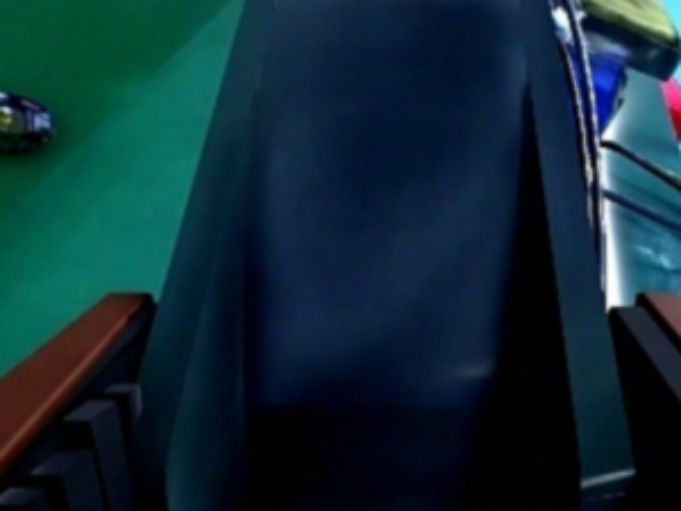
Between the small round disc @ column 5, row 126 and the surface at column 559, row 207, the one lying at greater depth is the small round disc @ column 5, row 126.
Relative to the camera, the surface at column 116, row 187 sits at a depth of 31 cm.
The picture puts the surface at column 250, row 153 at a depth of 8 cm.
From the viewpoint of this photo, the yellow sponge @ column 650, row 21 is 35 cm away.
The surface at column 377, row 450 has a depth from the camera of 7 cm.
